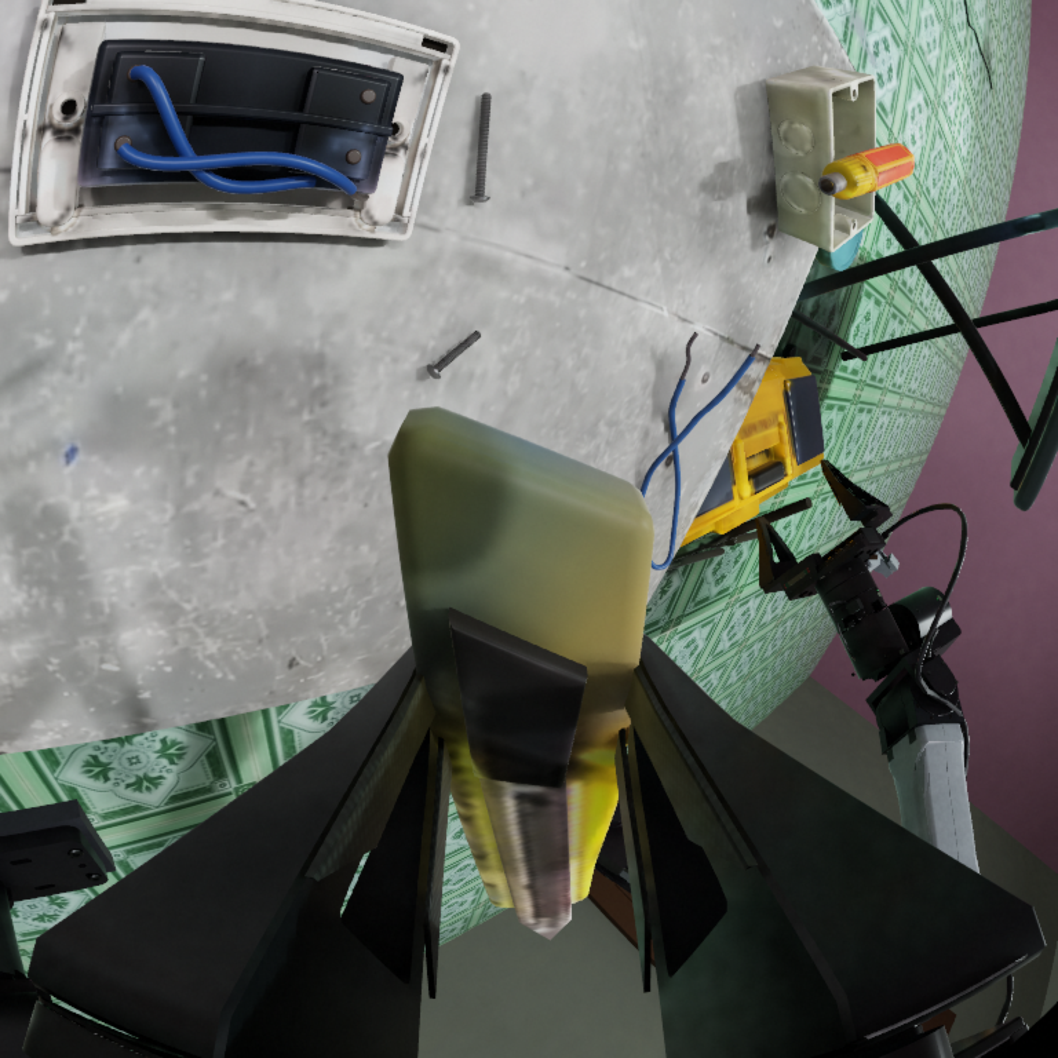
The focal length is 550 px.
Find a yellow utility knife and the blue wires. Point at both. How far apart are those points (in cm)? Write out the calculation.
Yellow utility knife: at (539, 744), depth ≈ 8.6 cm
Blue wires: at (730, 386), depth ≈ 27.4 cm
Difference across the image ≈ 15.5 cm
Depth difference = 27.4 - 8.6 = 18.8 cm
Straight-line distance = √(difference across the image² + depth difference²) = √(15.5² + 18.8²) = 24.4 cm
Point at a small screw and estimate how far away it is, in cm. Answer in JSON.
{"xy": [481, 168], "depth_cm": 15.3}
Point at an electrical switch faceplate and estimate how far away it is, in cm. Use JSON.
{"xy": [307, 77], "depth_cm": 9.2}
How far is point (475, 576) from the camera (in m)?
0.072
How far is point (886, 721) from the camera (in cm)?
40.6
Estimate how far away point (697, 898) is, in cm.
7.0
